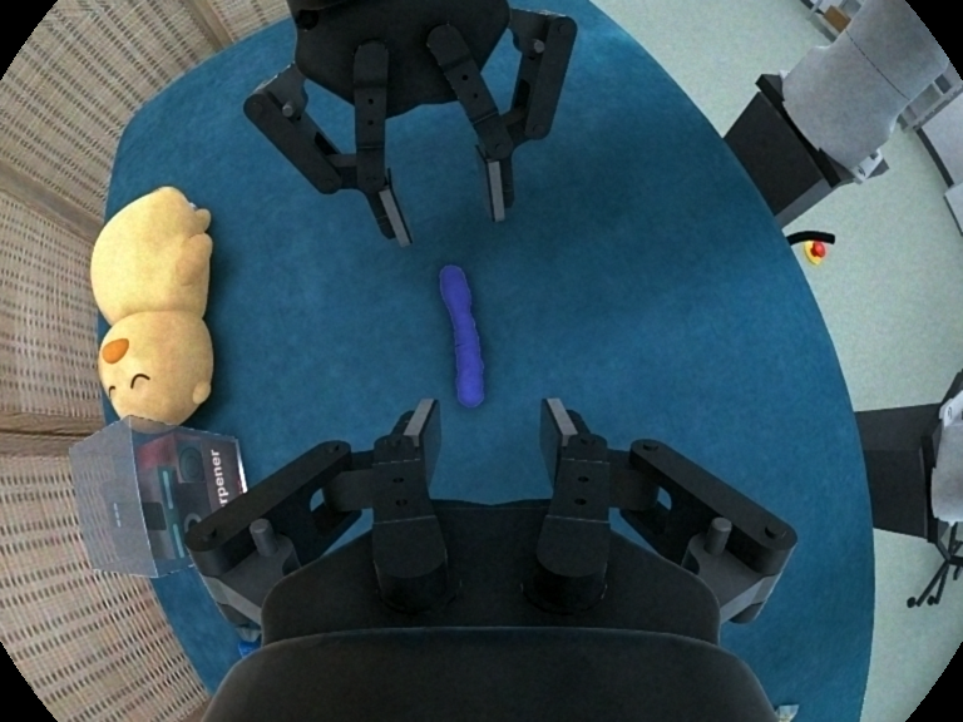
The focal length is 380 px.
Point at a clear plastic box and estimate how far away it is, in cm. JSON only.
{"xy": [143, 481], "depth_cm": 14.8}
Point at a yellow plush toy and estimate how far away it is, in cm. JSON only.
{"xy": [168, 381], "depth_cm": 20.2}
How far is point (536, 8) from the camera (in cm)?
33.1
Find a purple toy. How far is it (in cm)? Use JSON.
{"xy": [457, 283], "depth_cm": 25.4}
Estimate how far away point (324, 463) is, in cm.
9.8
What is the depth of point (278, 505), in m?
0.078
